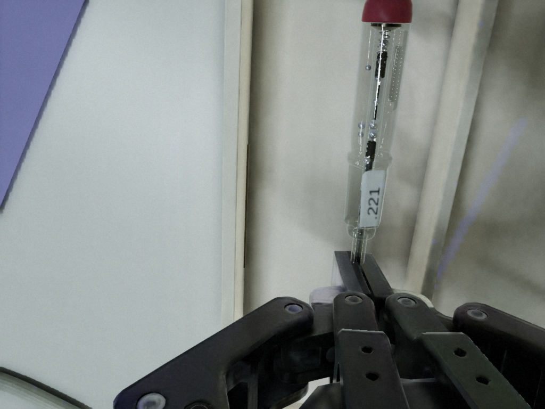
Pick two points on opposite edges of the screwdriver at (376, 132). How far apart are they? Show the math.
Physical span ≈ 1.4 cm
Edge pixels: (351, 129), (394, 135)
Span in pixels = √((394 − 351)² + (135 − 129)²) = 43 px
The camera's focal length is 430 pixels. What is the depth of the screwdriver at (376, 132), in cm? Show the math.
Distance from the camera = focal length × physical span ÷ span in pixels = 430 × 1.4 ÷ 43 = 14.0 cm
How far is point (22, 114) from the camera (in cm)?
18.3
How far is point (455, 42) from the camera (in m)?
0.166
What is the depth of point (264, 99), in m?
0.181
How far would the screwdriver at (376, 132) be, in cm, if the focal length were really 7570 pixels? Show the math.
Distance from the camera = focal length × physical span ÷ span in pixels = 7570 × 1.4 ÷ 43 = 246.5 cm
